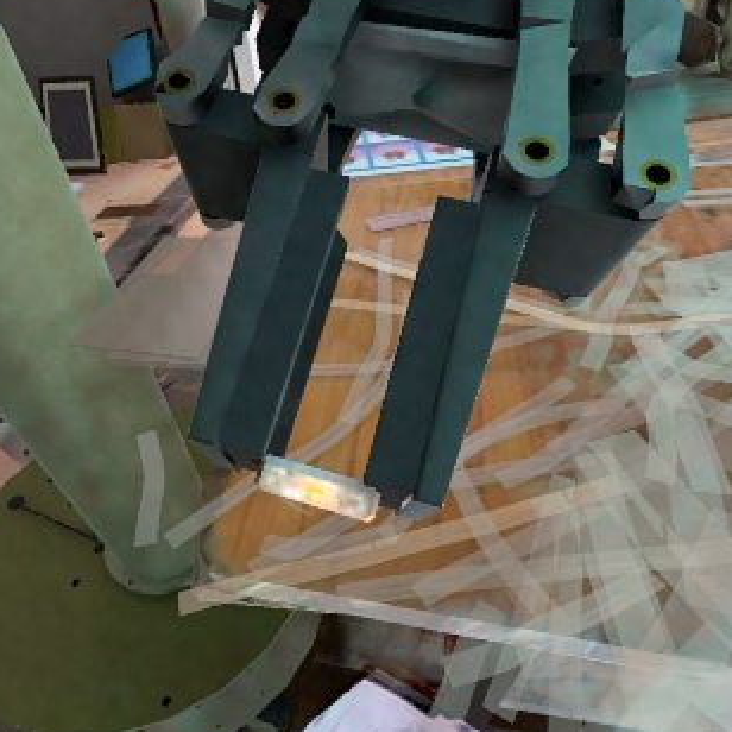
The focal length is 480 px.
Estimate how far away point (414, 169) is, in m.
0.525
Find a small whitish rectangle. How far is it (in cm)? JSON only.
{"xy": [307, 483], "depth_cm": 7.9}
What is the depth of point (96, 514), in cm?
57.5
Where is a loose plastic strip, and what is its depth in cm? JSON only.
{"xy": [217, 590], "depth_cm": 21.4}
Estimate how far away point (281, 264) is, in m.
0.083
